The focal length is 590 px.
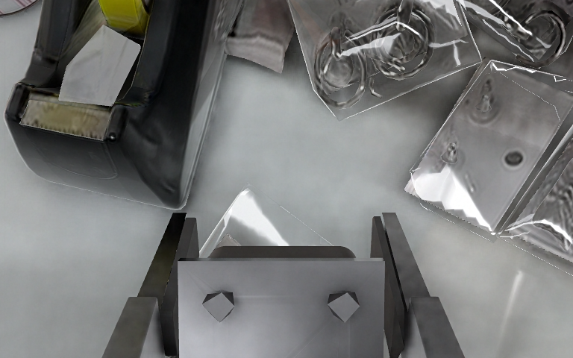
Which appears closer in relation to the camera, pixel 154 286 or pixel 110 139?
pixel 154 286

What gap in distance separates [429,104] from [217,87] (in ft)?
0.261

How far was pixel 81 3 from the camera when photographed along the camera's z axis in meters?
0.187

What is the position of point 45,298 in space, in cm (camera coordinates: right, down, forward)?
(-8.7, 4.3, 21.2)

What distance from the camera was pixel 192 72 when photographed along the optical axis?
0.632 feet

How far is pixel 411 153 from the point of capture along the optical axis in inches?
8.54

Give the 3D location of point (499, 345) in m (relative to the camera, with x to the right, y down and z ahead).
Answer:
(0.074, 0.058, 0.205)

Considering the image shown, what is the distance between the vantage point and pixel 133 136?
171mm

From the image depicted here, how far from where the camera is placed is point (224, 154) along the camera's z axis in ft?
0.718

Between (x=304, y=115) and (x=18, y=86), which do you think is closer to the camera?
(x=18, y=86)

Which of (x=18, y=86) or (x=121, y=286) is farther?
(x=121, y=286)

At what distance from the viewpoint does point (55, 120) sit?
165 mm

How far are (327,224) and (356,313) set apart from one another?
136 millimetres

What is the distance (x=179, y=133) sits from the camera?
194 millimetres

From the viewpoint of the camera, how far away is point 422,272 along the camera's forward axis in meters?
0.210

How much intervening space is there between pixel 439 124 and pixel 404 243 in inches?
2.86

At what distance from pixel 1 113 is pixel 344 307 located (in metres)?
0.194

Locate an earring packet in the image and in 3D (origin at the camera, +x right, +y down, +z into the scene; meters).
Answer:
(488, 178), at (0.067, 0.000, 0.196)
